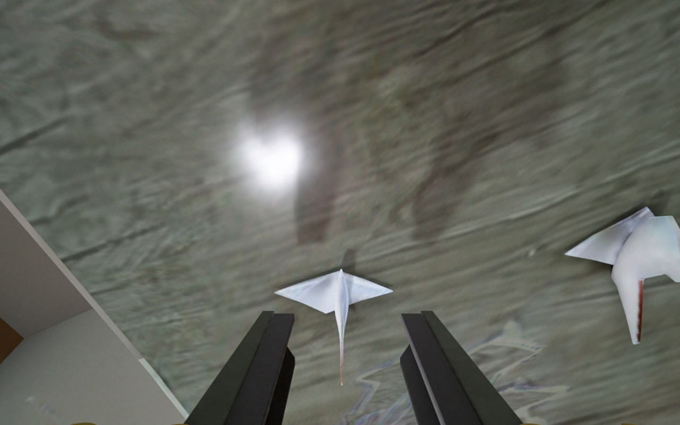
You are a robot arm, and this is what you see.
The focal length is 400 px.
<question>Camera distance of the point at (527, 262)? Report lengths in cm. Reply in plain English.</question>
<answer>Roughly 20.1 centimeters from the viewpoint.</answer>
<question>Is the point at (558, 313) nearer to the point the photo was taken from than the paper crane at (344, 292)? Write 1 for yes and 0 for no.</question>
<answer>0</answer>
<question>What is the depth value of the point at (671, 284)? Report lengths in cm. Reply in plain English.</question>
<answer>20.8 centimeters or so.</answer>
